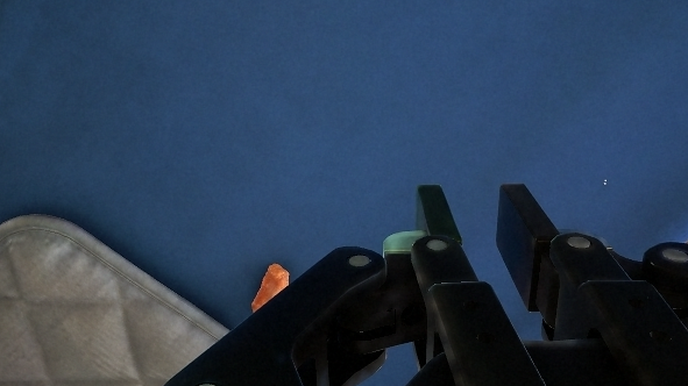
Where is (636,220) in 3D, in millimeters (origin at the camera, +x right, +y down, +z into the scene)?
(144, 13, 278)

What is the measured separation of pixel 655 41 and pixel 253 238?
20.7 cm

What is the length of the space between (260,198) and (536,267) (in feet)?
0.542

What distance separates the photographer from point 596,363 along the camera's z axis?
0.094 m

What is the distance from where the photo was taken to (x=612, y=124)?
0.259 metres

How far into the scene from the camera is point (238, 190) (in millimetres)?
275

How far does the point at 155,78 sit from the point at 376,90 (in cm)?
10.1

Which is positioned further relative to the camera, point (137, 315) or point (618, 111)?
point (137, 315)

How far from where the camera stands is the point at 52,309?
28.8 cm

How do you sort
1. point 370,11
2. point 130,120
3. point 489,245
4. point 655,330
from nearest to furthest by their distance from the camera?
point 655,330 → point 370,11 → point 130,120 → point 489,245

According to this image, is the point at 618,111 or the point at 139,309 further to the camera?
the point at 139,309

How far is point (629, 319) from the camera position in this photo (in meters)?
0.094

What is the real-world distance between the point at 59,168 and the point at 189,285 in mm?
87

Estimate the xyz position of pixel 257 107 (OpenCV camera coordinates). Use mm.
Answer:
(-40, -40, 259)

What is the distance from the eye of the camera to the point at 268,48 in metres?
0.248

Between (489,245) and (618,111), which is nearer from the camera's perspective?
(618,111)

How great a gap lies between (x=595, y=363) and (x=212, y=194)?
0.699ft

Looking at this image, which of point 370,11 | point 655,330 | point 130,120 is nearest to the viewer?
point 655,330

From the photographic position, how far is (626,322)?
0.093 metres

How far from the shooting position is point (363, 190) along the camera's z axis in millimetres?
274

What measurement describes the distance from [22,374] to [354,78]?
24.4 centimetres

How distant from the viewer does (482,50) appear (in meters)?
0.247

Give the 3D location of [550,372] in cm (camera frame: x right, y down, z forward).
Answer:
(3.4, 2.9, 9.2)
